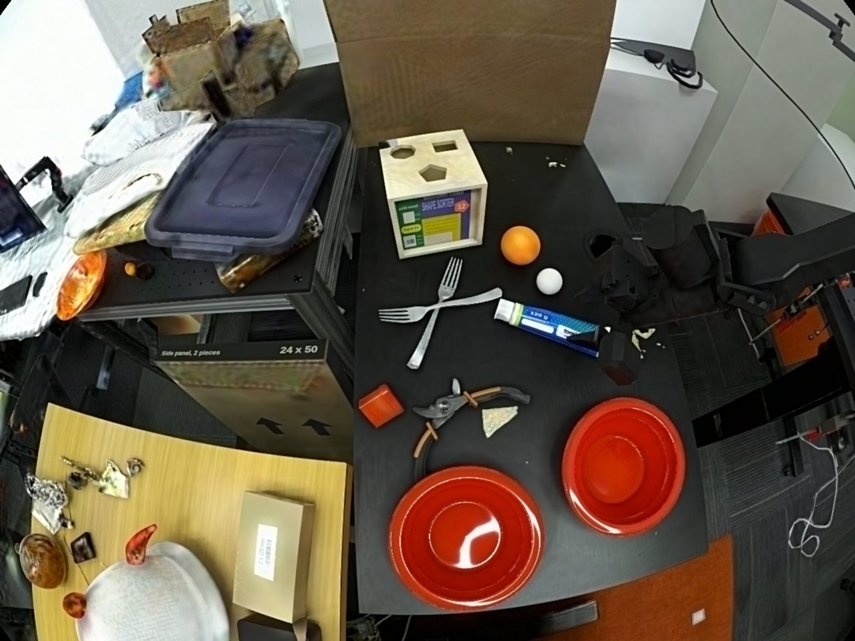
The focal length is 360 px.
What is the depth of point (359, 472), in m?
0.440
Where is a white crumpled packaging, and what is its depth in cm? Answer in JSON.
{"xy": [137, 131], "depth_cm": 42.9}
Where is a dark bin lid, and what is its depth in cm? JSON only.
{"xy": [258, 174], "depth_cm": 52.5}
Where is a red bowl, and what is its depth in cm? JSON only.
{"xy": [481, 554], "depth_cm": 38.0}
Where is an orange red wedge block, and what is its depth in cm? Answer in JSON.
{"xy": [383, 409], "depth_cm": 45.5}
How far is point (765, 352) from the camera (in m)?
1.092
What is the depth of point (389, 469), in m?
0.440
